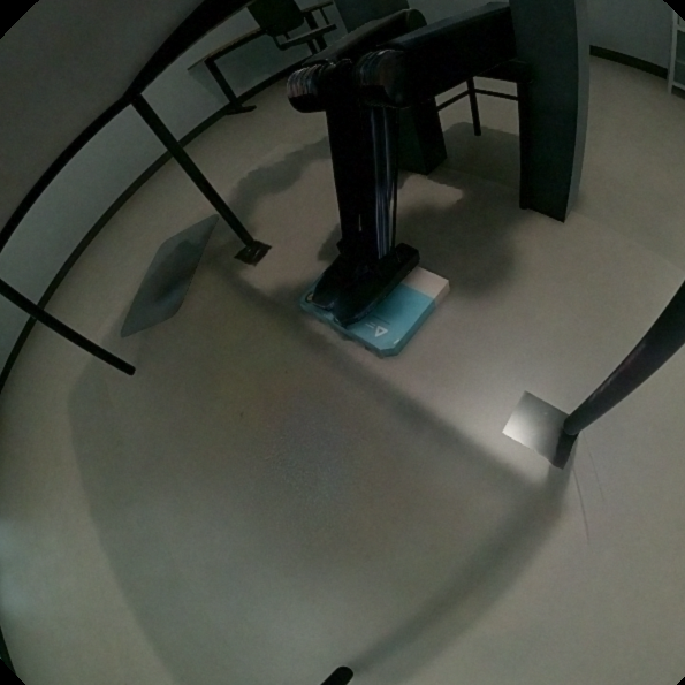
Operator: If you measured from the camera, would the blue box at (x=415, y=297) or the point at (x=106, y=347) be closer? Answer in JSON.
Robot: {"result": "blue box at (x=415, y=297)"}
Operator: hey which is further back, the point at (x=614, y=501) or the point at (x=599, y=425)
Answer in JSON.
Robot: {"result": "point at (x=599, y=425)"}
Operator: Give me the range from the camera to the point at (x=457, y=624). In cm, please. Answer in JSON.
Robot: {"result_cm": 41.0}
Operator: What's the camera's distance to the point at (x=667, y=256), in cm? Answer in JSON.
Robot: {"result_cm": 55.0}
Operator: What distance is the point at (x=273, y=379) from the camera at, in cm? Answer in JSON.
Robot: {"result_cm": 82.3}
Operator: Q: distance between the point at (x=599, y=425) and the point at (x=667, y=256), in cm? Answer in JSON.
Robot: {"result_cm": 57.5}
